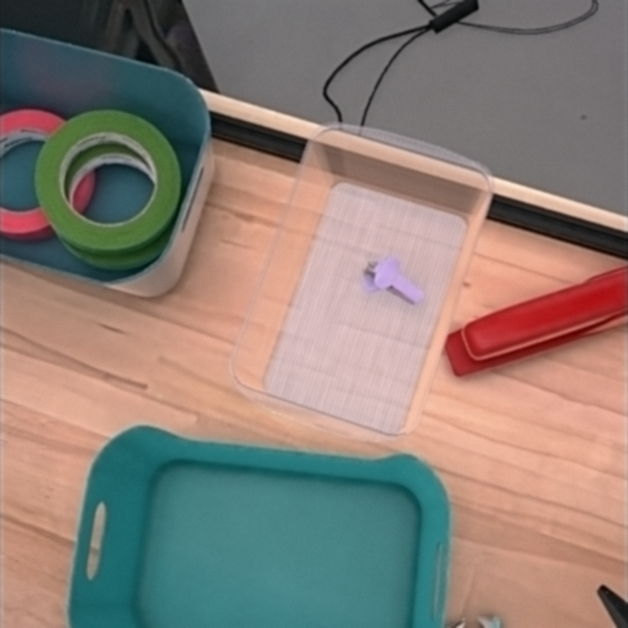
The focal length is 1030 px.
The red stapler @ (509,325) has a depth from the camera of 840 millimetres.
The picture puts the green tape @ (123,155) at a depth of 920 millimetres.
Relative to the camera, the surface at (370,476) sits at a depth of 861 millimetres.
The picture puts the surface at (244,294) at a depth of 928 millimetres.
